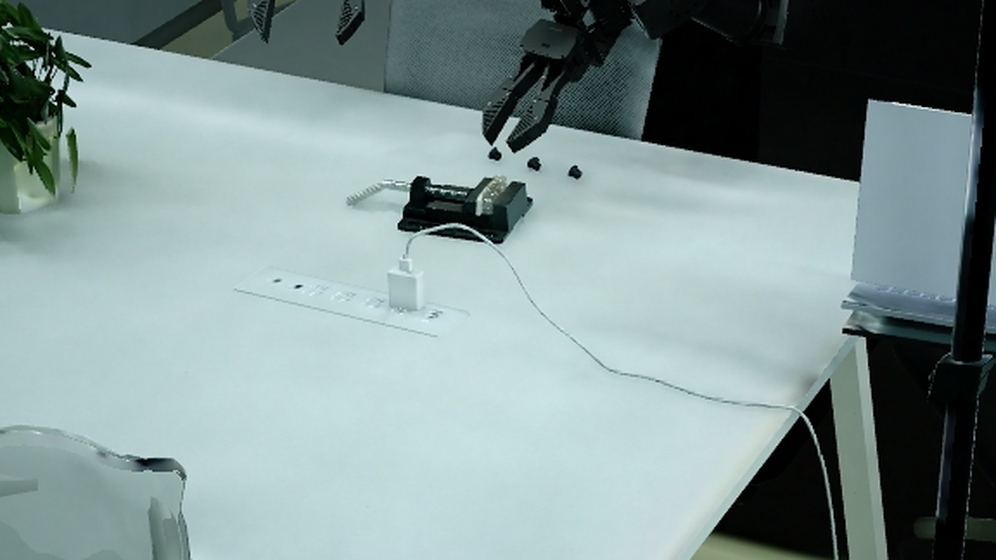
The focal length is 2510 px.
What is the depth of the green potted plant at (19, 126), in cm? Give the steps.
True size ≈ 28.7 cm
Endpoints: (19, 1), (19, 214)
Size in pixels = 214 − 1 = 213 px
Distance from the camera = focal length × true size ÷ size in pixels = 2510 × 28.7 ÷ 213 = 338.2 cm
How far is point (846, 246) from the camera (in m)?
3.30
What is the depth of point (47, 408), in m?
2.97
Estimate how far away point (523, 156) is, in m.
3.56
